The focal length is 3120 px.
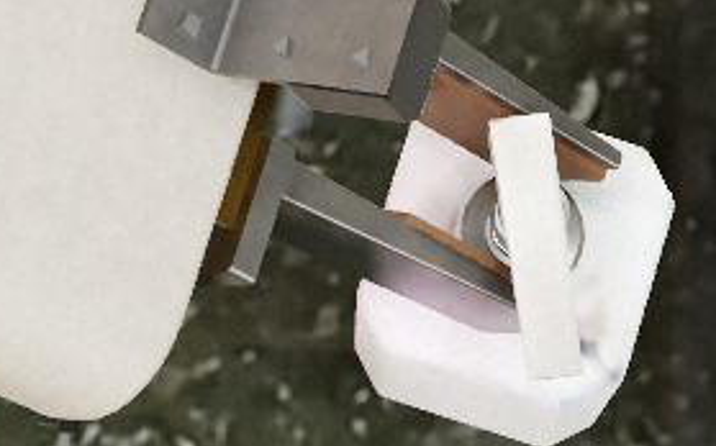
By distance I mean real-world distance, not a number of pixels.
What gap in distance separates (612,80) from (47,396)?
33.0cm

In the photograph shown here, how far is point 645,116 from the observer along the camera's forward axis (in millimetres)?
839

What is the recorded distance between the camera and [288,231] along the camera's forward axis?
0.595 metres

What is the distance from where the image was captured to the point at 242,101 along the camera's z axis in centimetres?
55.5

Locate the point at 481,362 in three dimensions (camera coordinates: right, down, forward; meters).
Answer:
(0.025, 0.029, 0.642)

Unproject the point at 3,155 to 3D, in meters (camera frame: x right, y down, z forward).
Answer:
(-0.059, -0.011, 0.521)

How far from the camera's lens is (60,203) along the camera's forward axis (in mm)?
529

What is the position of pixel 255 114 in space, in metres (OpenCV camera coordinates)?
(-0.019, -0.020, 0.564)

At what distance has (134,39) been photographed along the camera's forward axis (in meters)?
0.539

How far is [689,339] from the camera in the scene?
821mm

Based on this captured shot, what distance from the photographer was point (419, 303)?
62.7 cm

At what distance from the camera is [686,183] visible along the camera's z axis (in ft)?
2.734

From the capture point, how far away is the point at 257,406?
0.822 metres

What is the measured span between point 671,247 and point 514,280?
9.36 inches
